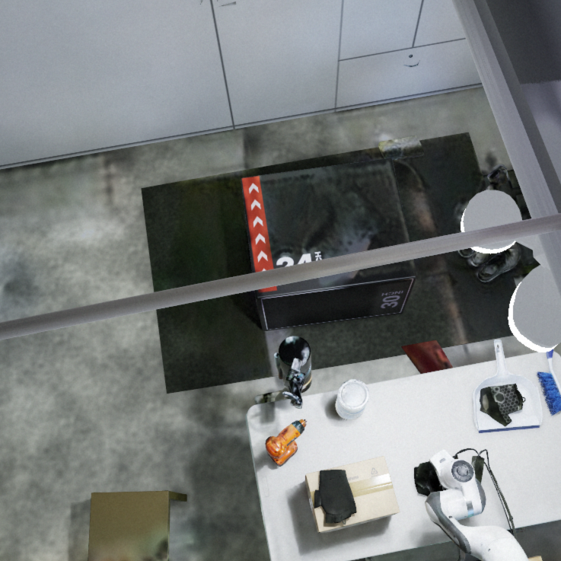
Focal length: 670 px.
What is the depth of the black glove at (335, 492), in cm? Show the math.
Actual span: about 16.8 cm
Edges: (335, 469), (335, 522)
Apparent span = 522 - 469 = 53 px
Distance from the camera = focal length * actual span / apparent span = 670 * 16.8 / 53 = 212.4 cm
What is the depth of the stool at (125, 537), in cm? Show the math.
Actual span: about 36.2 cm
Edges: (89, 537), (169, 537)
Apparent span = 169 - 89 = 80 px
Distance from the camera = focal length * actual span / apparent span = 670 * 36.2 / 80 = 303.2 cm
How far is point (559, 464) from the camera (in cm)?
242.2
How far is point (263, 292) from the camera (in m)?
3.08
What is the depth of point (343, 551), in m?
2.35
